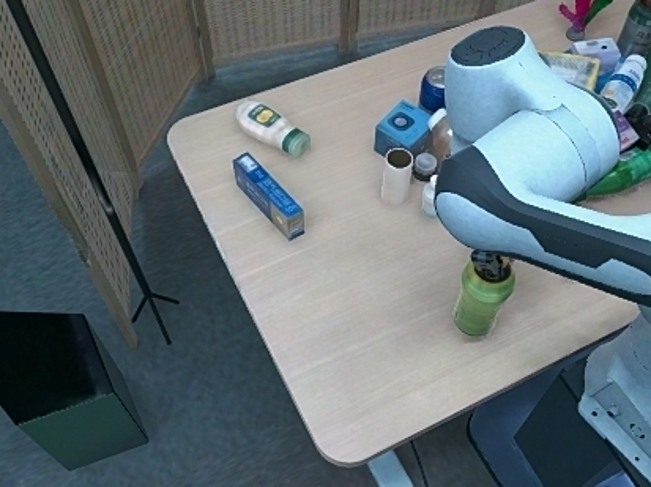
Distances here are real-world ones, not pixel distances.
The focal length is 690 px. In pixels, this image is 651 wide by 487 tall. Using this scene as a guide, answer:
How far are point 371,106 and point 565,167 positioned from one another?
0.752 m

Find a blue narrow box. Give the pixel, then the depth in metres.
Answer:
(281, 200), 1.102 metres

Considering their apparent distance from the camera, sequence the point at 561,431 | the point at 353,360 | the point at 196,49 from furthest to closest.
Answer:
the point at 196,49 > the point at 561,431 > the point at 353,360

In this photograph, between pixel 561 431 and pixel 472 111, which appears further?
pixel 561 431

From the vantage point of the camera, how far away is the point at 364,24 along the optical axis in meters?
2.325

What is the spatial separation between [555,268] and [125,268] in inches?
55.81

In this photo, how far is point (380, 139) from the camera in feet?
3.961

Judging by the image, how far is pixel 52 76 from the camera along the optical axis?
3.620 ft

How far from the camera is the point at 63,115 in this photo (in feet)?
3.835

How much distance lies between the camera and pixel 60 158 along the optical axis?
1.339 m

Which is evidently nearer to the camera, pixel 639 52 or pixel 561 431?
pixel 561 431

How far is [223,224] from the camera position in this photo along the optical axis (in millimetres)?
1157

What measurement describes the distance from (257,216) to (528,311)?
1.528 ft

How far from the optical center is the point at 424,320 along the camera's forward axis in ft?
3.469

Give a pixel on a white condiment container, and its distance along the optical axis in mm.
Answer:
[260,120], 1229 mm

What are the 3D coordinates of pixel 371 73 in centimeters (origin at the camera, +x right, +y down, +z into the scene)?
(9.0, -33.3, 135.5)

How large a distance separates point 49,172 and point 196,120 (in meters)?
0.275

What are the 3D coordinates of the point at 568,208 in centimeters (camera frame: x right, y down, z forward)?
(18.7, -2.7, 52.8)

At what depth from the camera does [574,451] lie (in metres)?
1.080
